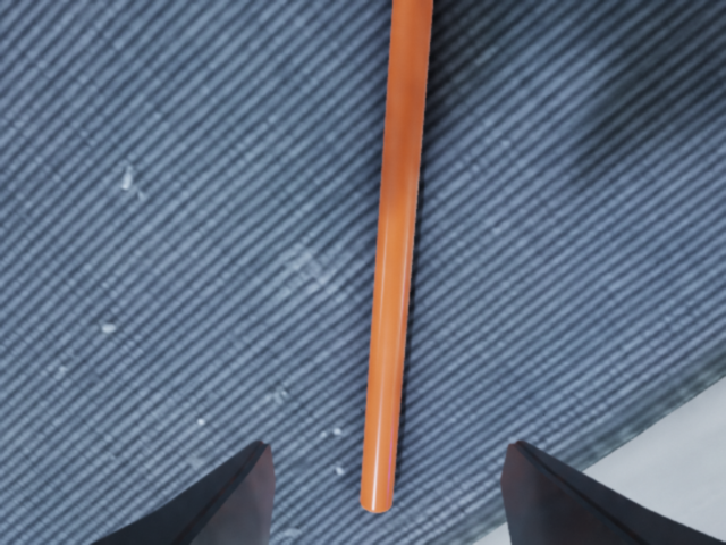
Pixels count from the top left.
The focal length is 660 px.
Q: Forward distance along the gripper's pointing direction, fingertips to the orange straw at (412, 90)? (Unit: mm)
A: The gripper's remaining advance to be level with the orange straw at (412, 90) is 66 mm.
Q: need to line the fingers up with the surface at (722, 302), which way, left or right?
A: To center on the surface at (722, 302), the arm must translate right.
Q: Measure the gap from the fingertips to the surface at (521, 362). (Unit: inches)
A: Measured at the fingertips, my distance to the surface at (521, 362) is 2.5 in.
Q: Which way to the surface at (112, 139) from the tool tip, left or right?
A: To grasp the surface at (112, 139), the jaws have to slide left.
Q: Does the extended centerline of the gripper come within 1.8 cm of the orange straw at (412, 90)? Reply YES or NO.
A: NO
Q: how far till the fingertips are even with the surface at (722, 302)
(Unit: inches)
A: To be level with the surface at (722, 302), the gripper must still advance 2.1 in.
